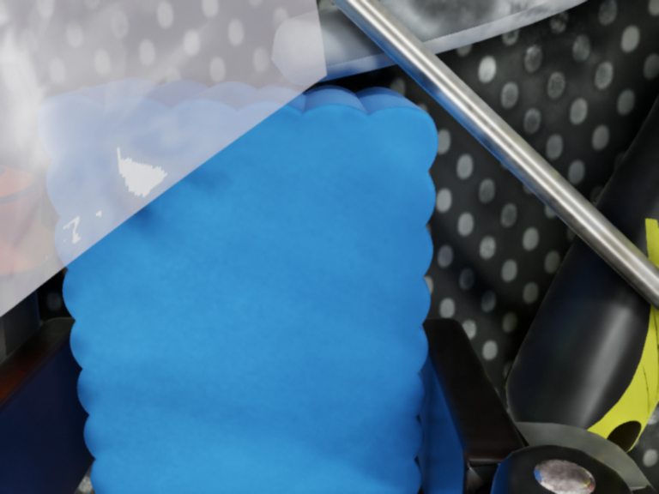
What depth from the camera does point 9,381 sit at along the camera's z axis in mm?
76

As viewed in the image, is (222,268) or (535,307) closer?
(222,268)

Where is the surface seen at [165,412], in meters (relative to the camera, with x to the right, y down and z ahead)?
(-0.022, 0.022, 0.083)

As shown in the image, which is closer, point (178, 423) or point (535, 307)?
point (178, 423)

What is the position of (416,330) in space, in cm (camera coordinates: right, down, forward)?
(1.1, 1.1, 8.0)

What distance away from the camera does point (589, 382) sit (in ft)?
0.30

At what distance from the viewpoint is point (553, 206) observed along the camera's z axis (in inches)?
3.23

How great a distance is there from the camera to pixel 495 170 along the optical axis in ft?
0.34

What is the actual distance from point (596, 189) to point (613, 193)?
0.53 inches

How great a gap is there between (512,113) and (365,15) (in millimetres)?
33

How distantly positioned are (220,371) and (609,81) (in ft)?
0.24

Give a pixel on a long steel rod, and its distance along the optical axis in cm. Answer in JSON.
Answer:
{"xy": [558, 194], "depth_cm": 8.1}

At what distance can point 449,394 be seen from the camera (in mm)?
73

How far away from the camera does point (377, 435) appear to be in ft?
0.28

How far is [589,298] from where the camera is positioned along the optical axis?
9.0 centimetres

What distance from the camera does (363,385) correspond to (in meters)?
0.08

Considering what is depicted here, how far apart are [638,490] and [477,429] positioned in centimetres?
1.6
